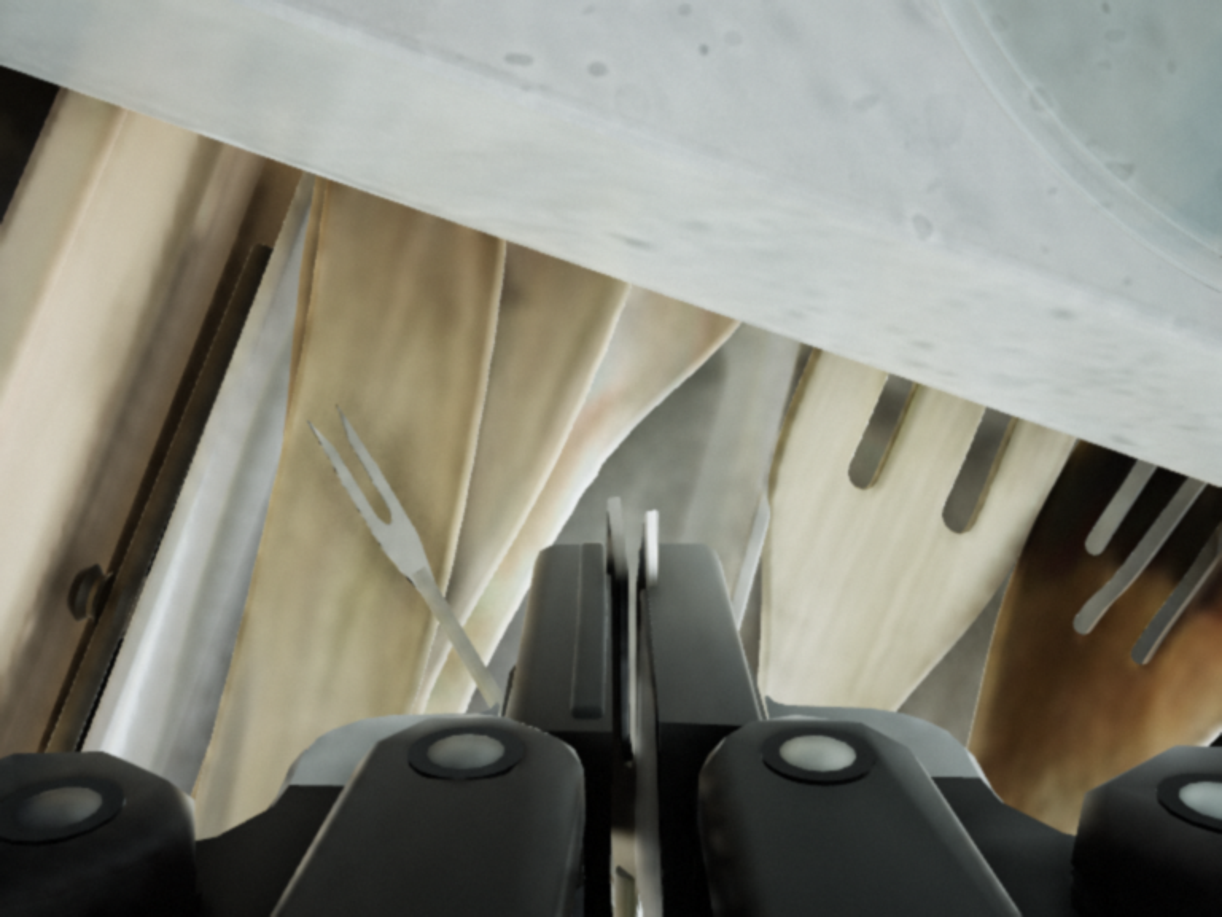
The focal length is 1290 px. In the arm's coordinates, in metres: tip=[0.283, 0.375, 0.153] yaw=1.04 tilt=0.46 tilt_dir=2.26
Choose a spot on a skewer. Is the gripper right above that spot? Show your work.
Skewer: pixel (396, 550)
Going straight down, the gripper lands at: (489, 680)
Error right in the picture ≈ -0.020 m
Error up in the picture ≈ 0.020 m
Picture right, in the arm's axes = (cos(yaw), sin(yaw)) = (cos(1.04), sin(1.04)) = (0.506, 0.862)
Picture up, in the arm's axes = (-sin(yaw), cos(yaw)) = (-0.862, 0.506)
Move = error right × picture right + error up × picture up = -0.020 × (0.506, 0.862) + 0.020 × (-0.862, 0.506) = (-0.027, -0.007) m
Target = tip + move = (0.283, 0.375) + (-0.027, -0.007) = (0.256, 0.368) m
Length of the move = √((-0.027)² + (-0.007)²) = 0.028 m
Lined up (within 0.02 m)? 0.028 ≥ 0.02, so no
